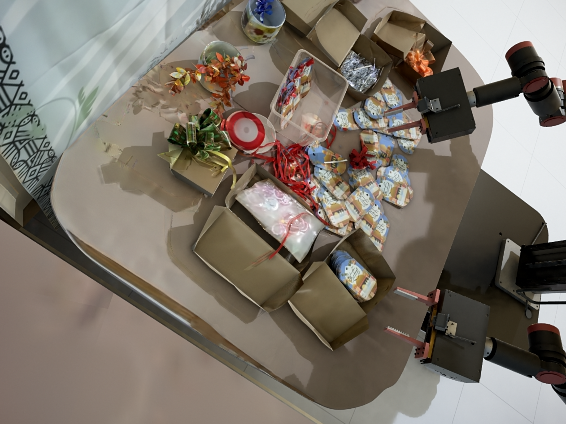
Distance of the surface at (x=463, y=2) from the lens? 203.3 centimeters
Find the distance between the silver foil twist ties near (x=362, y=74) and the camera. 98.9 centimeters
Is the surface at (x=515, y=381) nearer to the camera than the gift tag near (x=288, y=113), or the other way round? the gift tag near (x=288, y=113)
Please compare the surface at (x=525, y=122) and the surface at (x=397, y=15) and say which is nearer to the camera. the surface at (x=397, y=15)
